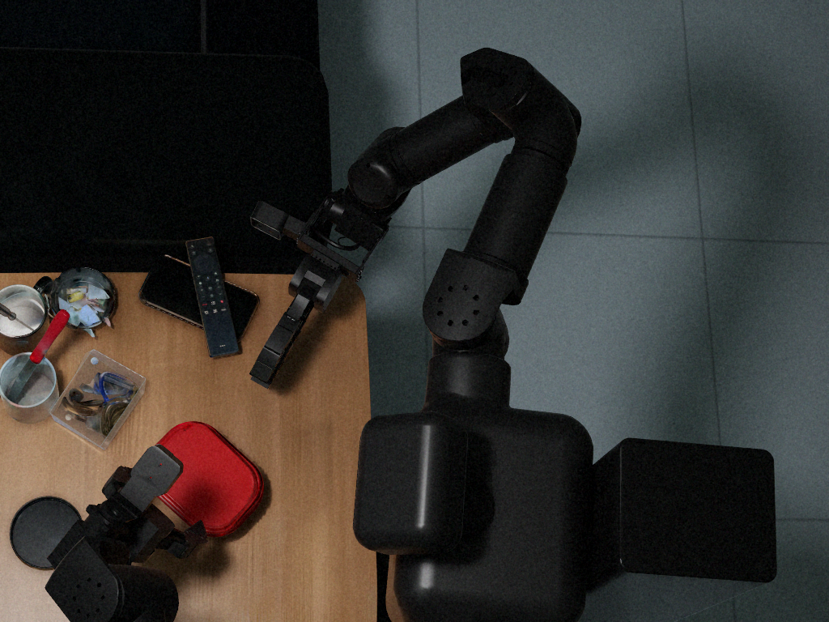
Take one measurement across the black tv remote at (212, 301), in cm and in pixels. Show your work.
Physical size ≈ 18.2 cm
Endpoints: (199, 239), (224, 355)
Apparent size = √((224 − 199)² + (355 − 239)²) = 119 px
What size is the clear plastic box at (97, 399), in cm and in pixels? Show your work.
Physical size ≈ 11.8 cm
Endpoints: (77, 433), (120, 363)
Apparent size = √((120 − 77)² + (433 − 363)²) = 82 px
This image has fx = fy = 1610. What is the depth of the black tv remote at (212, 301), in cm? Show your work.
Depth = focal length × physical size / apparent size = 1610 × 18.2 / 119 = 246.2 cm
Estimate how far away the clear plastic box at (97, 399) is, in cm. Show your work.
Depth = focal length × physical size / apparent size = 1610 × 11.8 / 82 = 231.7 cm
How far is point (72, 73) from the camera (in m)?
2.468
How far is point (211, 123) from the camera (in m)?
2.480
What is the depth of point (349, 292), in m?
2.387
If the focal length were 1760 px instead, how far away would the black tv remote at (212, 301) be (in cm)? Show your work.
Depth = focal length × physical size / apparent size = 1760 × 18.2 / 119 = 269.2 cm
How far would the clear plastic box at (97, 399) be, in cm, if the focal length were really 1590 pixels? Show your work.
Depth = focal length × physical size / apparent size = 1590 × 11.8 / 82 = 228.8 cm
